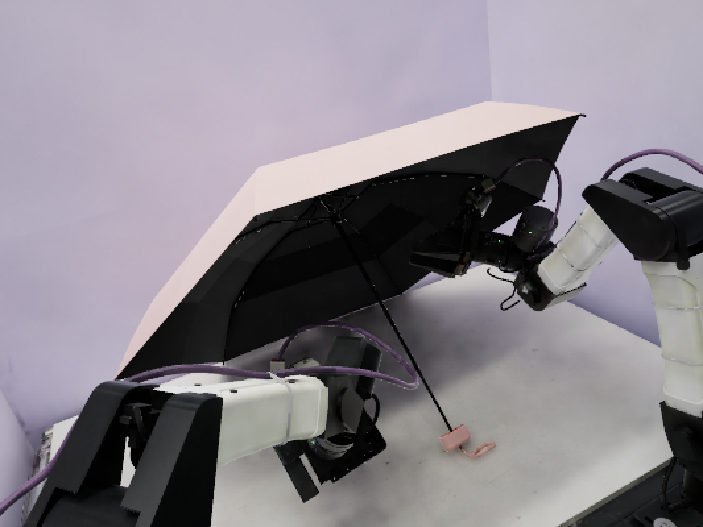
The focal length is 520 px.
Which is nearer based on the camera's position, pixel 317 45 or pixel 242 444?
pixel 242 444

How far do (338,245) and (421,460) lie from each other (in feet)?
1.710

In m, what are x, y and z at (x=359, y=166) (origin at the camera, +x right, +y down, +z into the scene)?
(0.009, -0.110, 0.593)

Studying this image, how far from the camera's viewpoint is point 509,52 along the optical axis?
118.2 cm

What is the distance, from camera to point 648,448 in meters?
0.786

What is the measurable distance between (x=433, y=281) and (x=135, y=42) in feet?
2.892

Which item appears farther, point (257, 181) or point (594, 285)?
point (594, 285)

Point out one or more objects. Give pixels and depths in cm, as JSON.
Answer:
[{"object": "umbrella", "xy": [289, 268], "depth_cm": 116.0}]

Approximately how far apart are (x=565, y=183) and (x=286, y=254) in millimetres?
629

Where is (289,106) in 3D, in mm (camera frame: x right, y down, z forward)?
(-129, -328, 1083)

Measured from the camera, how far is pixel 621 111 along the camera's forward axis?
0.970m

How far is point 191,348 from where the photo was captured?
100.9 centimetres

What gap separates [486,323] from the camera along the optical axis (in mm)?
1160

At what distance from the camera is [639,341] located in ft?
3.333

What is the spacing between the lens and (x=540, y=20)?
3.534 feet

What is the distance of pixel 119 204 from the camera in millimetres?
1006

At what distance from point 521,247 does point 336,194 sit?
1.179 ft

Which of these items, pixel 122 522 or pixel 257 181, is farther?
pixel 257 181
